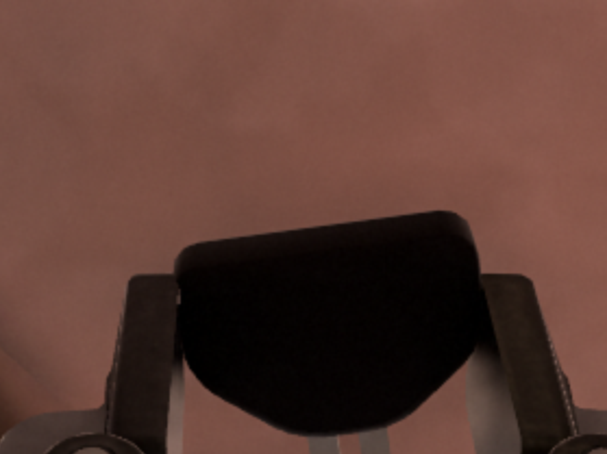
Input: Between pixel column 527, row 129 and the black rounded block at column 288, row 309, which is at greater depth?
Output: pixel column 527, row 129
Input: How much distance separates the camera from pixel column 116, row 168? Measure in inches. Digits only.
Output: 8.3
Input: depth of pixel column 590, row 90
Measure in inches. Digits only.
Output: 8.0
